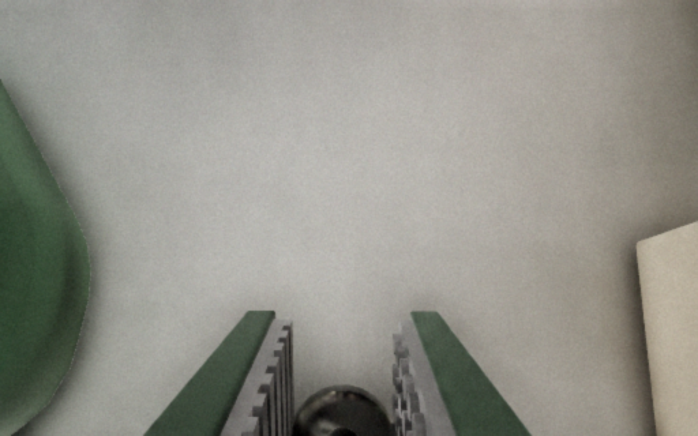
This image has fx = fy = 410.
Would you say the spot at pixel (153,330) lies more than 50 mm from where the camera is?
yes
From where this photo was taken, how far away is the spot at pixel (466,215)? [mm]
111 mm
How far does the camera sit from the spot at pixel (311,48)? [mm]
124 mm
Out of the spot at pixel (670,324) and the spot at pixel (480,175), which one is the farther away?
the spot at pixel (480,175)
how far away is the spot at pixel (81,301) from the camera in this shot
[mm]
101 mm
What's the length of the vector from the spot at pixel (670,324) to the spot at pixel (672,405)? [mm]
17 mm
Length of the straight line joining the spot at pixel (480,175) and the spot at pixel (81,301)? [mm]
107 mm
